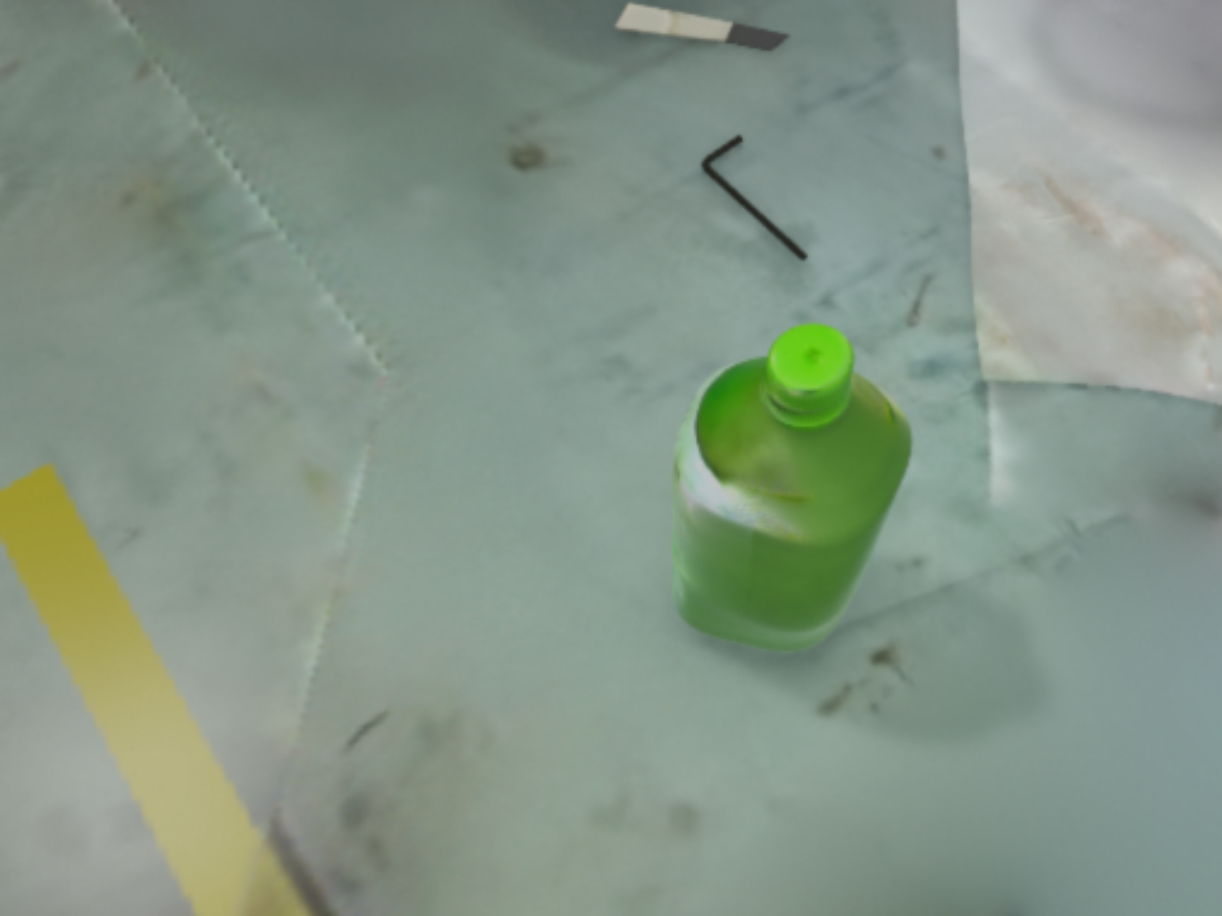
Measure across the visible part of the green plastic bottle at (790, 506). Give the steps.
Real size: about 8.2 cm
Edges: (672, 479), (881, 528)
Size in pixels = sqrt((881 - 672)^2 + (528 - 479)^2) = 215 px
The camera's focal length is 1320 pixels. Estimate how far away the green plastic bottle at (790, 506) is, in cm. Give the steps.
Depth = focal length * real size / size in pixels = 1320 * 8.2 / 215 = 50.3 cm
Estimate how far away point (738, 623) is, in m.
0.584
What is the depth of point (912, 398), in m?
0.687
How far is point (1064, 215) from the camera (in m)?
0.723
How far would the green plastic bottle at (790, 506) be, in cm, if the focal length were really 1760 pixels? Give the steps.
Depth = focal length * real size / size in pixels = 1760 * 8.2 / 215 = 67.1 cm
